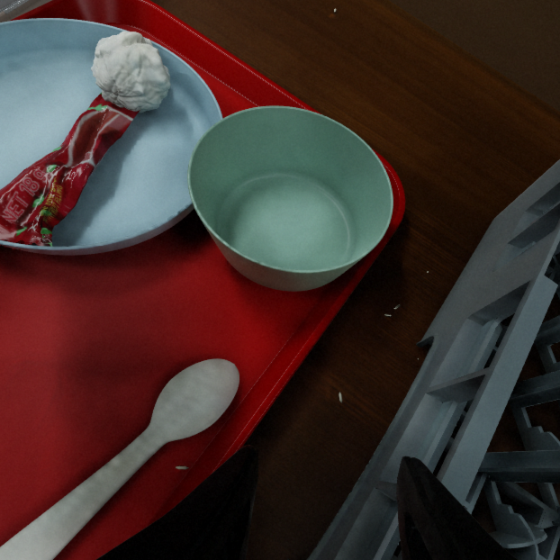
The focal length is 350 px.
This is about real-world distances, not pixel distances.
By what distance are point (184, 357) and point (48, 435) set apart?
0.076m

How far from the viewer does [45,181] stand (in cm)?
24.0

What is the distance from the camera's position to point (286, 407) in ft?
0.667

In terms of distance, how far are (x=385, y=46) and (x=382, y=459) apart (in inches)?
15.51

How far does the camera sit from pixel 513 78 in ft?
1.280

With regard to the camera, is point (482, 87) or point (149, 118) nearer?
point (149, 118)

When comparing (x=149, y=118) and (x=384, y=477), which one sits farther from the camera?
(x=149, y=118)

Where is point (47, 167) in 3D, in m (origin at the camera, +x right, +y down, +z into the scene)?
(-0.134, -0.059, 0.244)

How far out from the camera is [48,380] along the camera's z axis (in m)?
0.198

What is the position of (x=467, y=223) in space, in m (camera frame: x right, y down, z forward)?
(0.158, -0.042, 0.290)

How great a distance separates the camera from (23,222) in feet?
0.747

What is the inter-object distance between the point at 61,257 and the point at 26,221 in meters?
0.024

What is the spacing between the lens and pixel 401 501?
7.6 cm

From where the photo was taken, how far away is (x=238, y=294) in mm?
233

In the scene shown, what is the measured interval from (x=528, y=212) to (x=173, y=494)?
0.271 m

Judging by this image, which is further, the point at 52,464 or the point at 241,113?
the point at 241,113

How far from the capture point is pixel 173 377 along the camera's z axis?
0.194m
